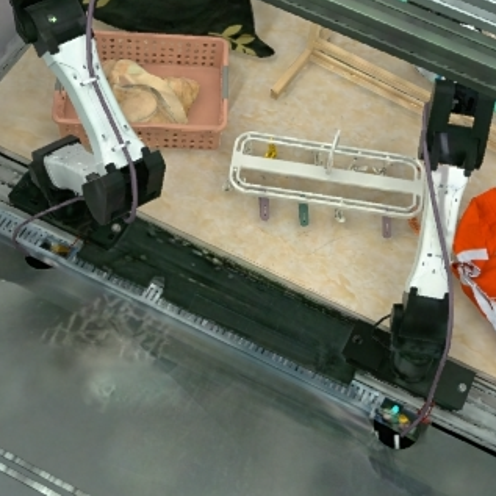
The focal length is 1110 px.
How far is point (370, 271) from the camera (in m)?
1.824
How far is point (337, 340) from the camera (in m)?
1.758
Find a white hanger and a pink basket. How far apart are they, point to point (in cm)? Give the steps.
White hanger: at (241, 157), depth ≈ 184.9 cm
Pink basket: at (215, 91), depth ≈ 202.2 cm
Offset across the image ≈ 13.2 cm
Depth offset = 202.2 − 184.9 = 17.3 cm
Distance = √(offset across the image² + depth offset²) = √(13.2² + 17.3²) = 21.8 cm
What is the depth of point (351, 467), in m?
1.664
